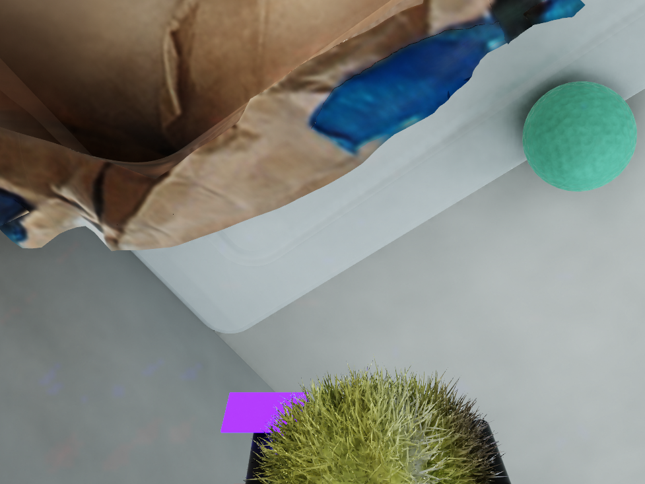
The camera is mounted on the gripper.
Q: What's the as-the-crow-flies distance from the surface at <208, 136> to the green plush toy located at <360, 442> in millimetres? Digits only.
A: 184
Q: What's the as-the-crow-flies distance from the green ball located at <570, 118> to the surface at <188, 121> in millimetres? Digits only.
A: 151
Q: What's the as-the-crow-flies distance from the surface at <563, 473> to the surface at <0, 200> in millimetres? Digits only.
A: 345
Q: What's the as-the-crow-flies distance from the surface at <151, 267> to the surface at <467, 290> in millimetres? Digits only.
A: 150
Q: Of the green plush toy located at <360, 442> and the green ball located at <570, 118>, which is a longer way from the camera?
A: green ball
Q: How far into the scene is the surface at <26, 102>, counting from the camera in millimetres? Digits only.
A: 302
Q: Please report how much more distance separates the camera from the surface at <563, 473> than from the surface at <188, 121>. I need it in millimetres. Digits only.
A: 116
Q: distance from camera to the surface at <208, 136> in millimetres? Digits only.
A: 303
